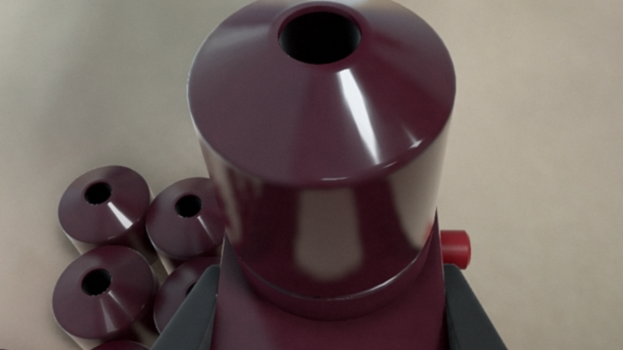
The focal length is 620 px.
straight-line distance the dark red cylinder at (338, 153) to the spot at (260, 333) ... 3.8 cm
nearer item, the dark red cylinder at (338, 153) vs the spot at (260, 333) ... The dark red cylinder at (338, 153)
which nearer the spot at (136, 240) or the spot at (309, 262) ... The spot at (309, 262)
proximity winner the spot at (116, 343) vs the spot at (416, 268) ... The spot at (416, 268)
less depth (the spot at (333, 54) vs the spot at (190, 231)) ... The spot at (333, 54)
